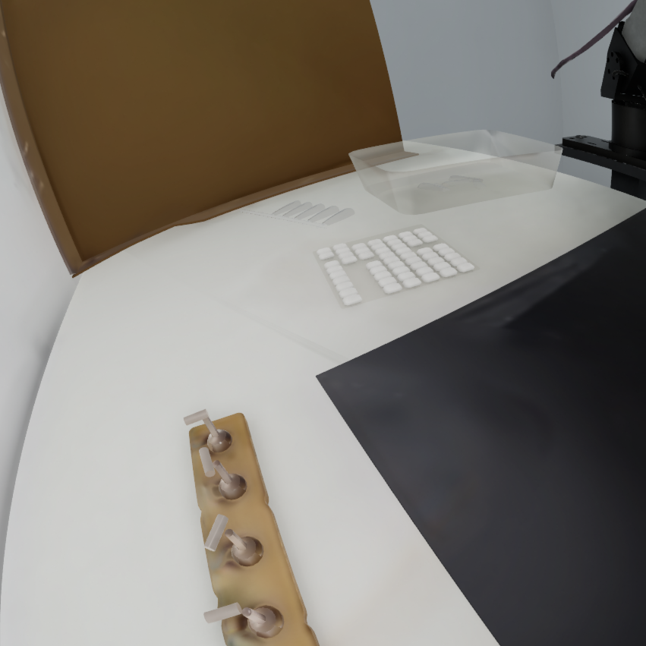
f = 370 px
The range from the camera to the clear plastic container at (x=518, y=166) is 25.6 centimetres.
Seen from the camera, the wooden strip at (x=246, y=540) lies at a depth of 9.2 centimetres.
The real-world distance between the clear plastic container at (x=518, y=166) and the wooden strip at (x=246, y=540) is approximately 30.7 centimetres.
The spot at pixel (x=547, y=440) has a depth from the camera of 10.6 centimetres.
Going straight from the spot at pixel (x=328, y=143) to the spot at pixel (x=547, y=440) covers 42.7 centimetres.
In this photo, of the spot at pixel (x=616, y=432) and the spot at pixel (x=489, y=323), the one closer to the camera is the spot at pixel (x=616, y=432).
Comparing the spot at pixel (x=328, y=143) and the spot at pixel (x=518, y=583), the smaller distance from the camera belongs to the spot at pixel (x=518, y=583).
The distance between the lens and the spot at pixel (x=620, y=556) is 6.7 centimetres.
